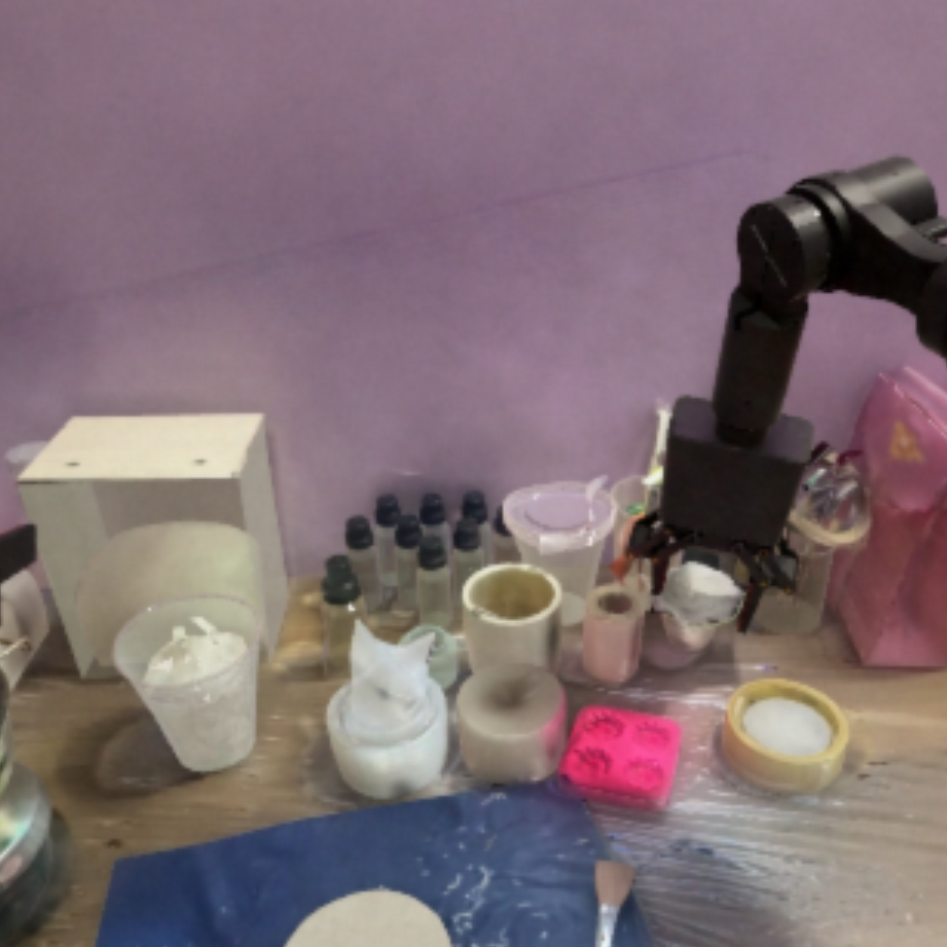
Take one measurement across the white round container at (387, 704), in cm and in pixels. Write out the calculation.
Real size ≈ 10.6 cm
Edges: (387, 645), (387, 798)
Size in the image = 798 − 645 = 153 px
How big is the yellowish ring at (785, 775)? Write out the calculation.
Real size ≈ 8.7 cm
Edges: (724, 725), (845, 749)
Size in the image = √((845 − 724)² + (749 − 725)²) = 123 px
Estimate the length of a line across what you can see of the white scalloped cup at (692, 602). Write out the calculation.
Real size ≈ 6.6 cm
Edges: (666, 629), (721, 574)
Size in the image = √((721 − 666)² + (629 − 574)²) = 78 px
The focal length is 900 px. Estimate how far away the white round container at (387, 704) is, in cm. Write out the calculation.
Distance = focal length × real size ÷ size in the image = 900 × 10.6 ÷ 153 = 62.4 cm
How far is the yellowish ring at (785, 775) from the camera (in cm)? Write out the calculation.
Distance = focal length × real size ÷ size in the image = 900 × 8.7 ÷ 123 = 63.7 cm
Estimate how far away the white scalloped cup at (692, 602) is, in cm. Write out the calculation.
Distance = focal length × real size ÷ size in the image = 900 × 6.6 ÷ 78 = 76.2 cm
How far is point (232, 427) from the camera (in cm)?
72.0
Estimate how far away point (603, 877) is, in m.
0.577
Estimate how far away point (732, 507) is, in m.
0.642
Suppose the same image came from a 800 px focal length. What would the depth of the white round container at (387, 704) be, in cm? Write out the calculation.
Distance = focal length × real size ÷ size in the image = 800 × 10.6 ÷ 153 = 55.4 cm
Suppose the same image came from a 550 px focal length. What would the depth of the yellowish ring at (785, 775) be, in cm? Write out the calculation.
Distance = focal length × real size ÷ size in the image = 550 × 8.7 ÷ 123 = 38.9 cm
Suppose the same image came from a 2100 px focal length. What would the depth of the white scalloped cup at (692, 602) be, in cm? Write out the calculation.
Distance = focal length × real size ÷ size in the image = 2100 × 6.6 ÷ 78 = 177.7 cm
